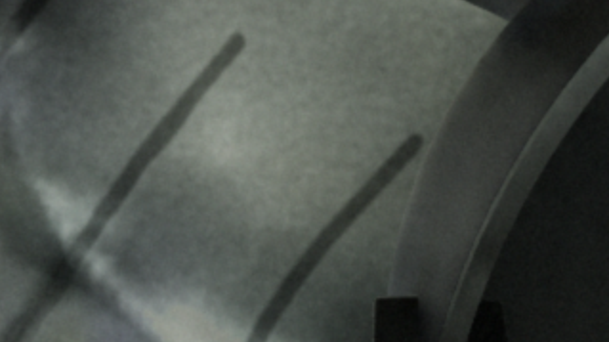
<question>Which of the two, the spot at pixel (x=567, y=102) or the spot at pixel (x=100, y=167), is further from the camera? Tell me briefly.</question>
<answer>the spot at pixel (x=100, y=167)</answer>
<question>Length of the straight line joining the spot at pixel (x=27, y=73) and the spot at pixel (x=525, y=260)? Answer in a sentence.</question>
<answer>They're about 4.3 inches apart.</answer>
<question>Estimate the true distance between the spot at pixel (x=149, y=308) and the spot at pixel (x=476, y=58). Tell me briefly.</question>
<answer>Around 3.5 inches, point to point.</answer>
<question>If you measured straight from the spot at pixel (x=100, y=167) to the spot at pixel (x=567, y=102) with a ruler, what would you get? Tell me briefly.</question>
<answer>About 5.8 inches apart.</answer>
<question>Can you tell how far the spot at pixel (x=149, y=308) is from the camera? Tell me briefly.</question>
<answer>Depth: 10.1 inches.</answer>
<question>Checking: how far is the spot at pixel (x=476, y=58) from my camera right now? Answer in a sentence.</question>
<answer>The depth is 9.7 inches.</answer>
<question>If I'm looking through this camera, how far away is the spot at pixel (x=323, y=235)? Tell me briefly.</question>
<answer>Roughly 10.0 inches from the viewpoint.</answer>
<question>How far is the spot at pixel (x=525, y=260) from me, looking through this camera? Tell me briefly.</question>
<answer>8.1 inches from the camera.</answer>
